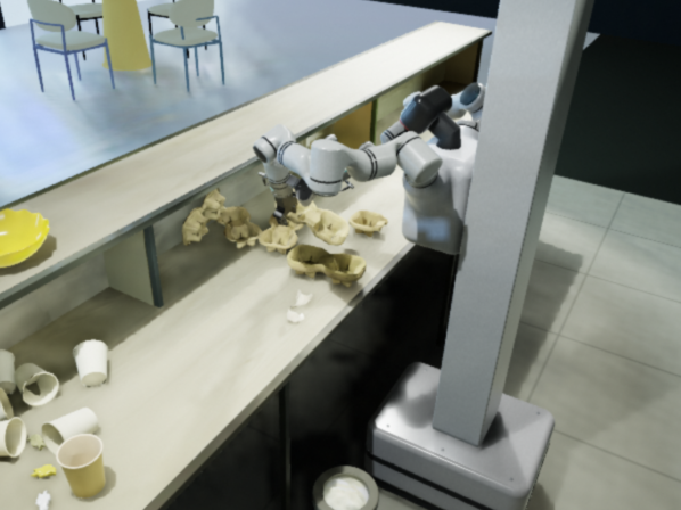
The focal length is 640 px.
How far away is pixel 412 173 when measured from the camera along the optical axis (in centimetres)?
141.6

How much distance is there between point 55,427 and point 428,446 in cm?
113.6

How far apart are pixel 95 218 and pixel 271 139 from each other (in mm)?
444

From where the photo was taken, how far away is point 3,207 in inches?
57.92

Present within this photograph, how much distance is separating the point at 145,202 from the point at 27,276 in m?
0.360

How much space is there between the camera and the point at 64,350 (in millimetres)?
1506

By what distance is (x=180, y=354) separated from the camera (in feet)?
4.948

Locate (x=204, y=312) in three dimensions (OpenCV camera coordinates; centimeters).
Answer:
(-35.4, 15.0, 165.1)

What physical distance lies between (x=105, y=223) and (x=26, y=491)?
1.886 ft

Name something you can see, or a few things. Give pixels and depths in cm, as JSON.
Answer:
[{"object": "yellow paper cup", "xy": [83, 455], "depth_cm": 118.9}, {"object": "trash bin", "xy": [338, 487], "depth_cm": 180.9}, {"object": "yellow bowl", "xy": [10, 229], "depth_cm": 136.0}]

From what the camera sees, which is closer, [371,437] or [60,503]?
[60,503]

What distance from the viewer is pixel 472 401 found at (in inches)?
73.17

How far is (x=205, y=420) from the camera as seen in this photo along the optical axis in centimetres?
133.4

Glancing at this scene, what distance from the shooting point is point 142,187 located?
1.596m

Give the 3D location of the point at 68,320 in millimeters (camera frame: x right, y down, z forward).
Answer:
(-686, 165, 1601)

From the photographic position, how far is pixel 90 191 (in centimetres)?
156.1

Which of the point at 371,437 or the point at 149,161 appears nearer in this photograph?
the point at 149,161

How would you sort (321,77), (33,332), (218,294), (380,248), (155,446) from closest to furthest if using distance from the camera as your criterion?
(155,446)
(33,332)
(218,294)
(380,248)
(321,77)
